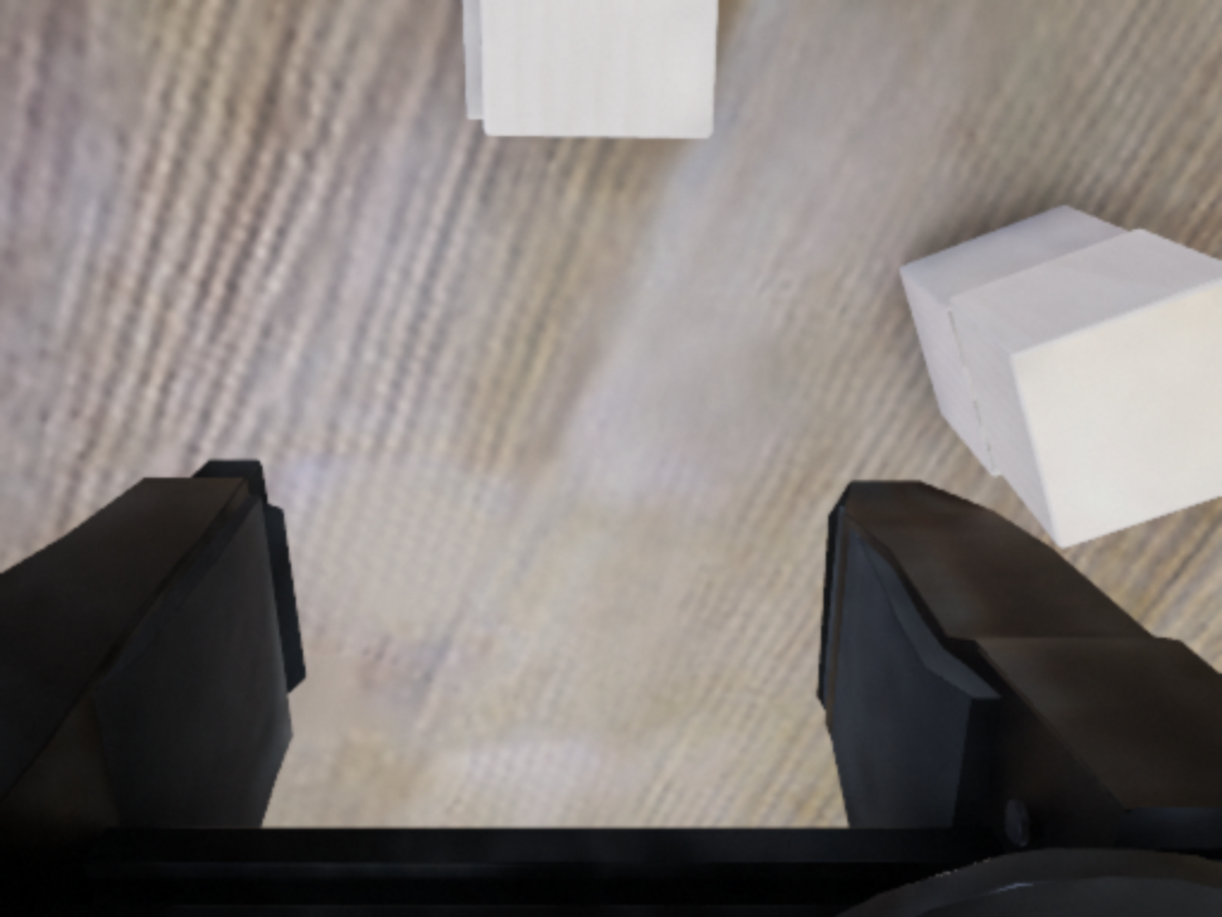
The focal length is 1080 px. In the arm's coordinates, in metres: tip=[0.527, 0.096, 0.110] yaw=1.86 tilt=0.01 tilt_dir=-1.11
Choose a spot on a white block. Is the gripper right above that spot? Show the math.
White block: pixel (1091, 462)
Going straight down, the gripper lands at: (587, 319)
Offset right in the picture ≈ 0.067 m
Offset up in the picture ≈ -0.003 m
Picture right, in the arm's axes = (cos(yaw), sin(yaw)) = (cos(1.86), sin(1.86)) = (-0.285, 0.958)
Picture up, in the arm's axes = (-sin(yaw), cos(yaw)) = (-0.958, -0.285)
Move = offset right × picture right + offset up × picture up = 0.067 × (-0.285, 0.958) + (-0.003) × (-0.958, -0.285) = (-0.016, 0.065) m
Goal = tip + move = (0.527, 0.096) + (-0.016, 0.065) = (0.511, 0.161) m
Distance to move = √((-0.016)² + 0.065²) = 0.067 m
Lined up (within 0.02 m)? 0.067 ≥ 0.02, so no
